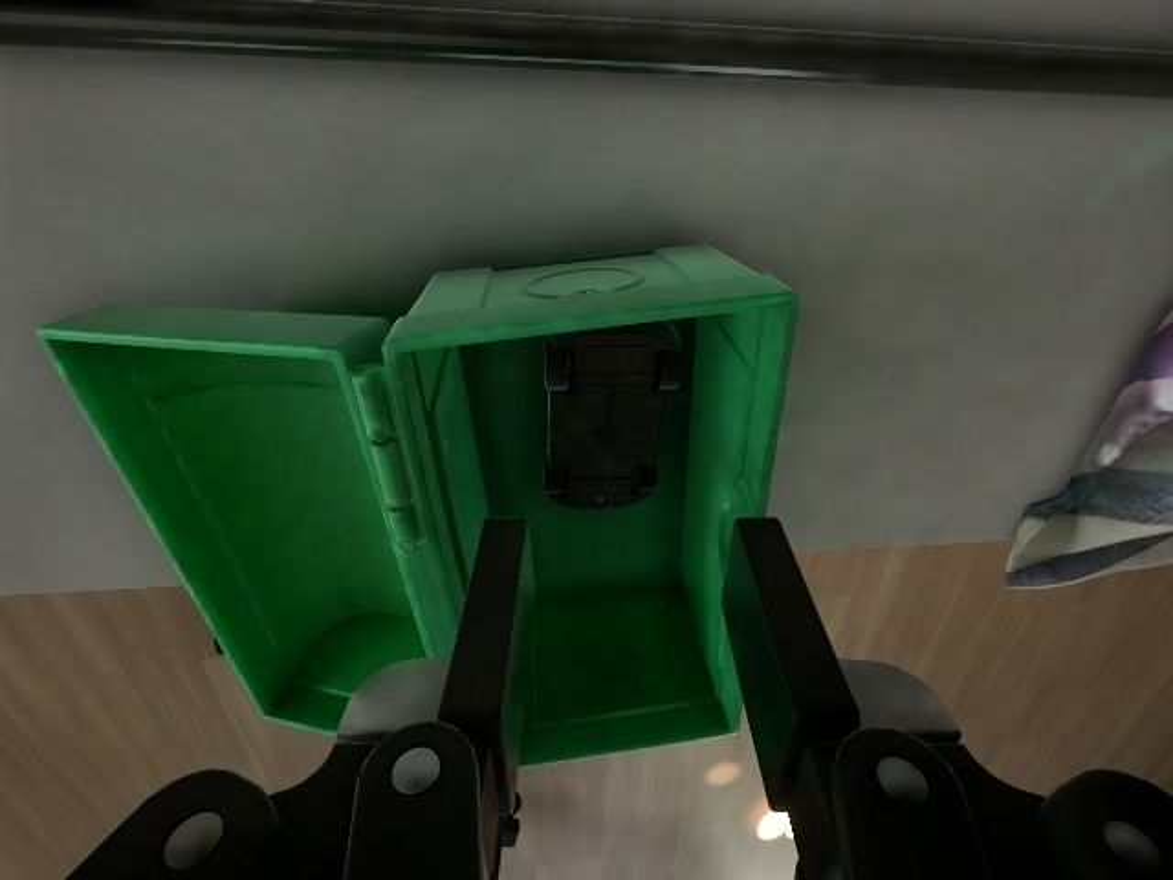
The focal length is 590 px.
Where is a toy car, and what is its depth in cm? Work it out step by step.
Pixel: (642, 360)
Edge pixels: (548, 413), (666, 415)
Apparent size = sqrt((666 - 548)^2 + (415 - 413)^2) = 118 px
Real size ≈ 3.1 cm
Distance = focal length * real size / apparent size = 590 * 3.1 / 118 = 15.5 cm
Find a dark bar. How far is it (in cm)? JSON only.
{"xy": [365, 33], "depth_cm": 12.0}
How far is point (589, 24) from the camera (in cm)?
12.6
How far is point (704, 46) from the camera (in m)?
0.130
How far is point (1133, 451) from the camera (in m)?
0.210
